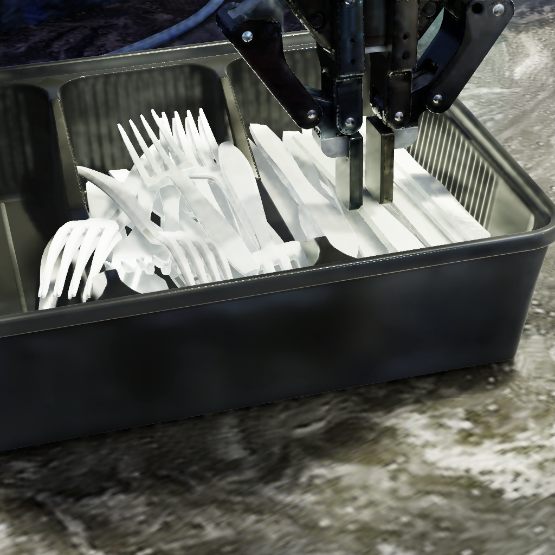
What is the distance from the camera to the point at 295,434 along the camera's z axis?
0.560 metres

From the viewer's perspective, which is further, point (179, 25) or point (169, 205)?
point (179, 25)

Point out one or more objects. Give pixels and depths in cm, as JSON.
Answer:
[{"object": "plastic fork", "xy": [213, 175], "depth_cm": 66.4}, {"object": "white fork", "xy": [243, 259], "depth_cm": 58.2}]

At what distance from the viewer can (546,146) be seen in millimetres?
775

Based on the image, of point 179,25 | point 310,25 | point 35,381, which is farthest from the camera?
point 179,25

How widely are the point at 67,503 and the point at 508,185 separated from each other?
230 millimetres

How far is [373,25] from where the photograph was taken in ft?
1.941

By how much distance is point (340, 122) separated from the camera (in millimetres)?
606

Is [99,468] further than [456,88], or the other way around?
[456,88]

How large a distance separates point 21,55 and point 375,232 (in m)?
0.372

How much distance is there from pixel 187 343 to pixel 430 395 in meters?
0.110

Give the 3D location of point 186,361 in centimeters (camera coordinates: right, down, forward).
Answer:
(-3.6, 3.3, 54.6)

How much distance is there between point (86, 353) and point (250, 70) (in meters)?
0.250

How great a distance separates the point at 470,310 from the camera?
0.571 meters

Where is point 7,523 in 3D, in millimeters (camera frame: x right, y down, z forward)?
(-101, 92, 517)

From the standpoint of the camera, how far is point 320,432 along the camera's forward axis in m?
0.561

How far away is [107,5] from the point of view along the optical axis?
3.174 ft

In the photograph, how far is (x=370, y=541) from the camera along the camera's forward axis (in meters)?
0.507
